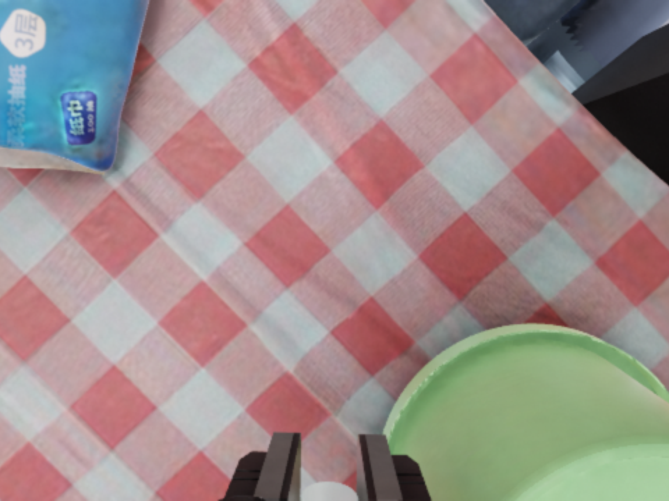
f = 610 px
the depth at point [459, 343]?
About 294 mm
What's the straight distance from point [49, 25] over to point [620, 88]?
About 400 mm
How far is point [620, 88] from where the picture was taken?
About 469 mm
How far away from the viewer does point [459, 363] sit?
About 290 mm
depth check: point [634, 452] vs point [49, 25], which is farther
Point [49, 25]
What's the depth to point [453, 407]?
About 259 mm
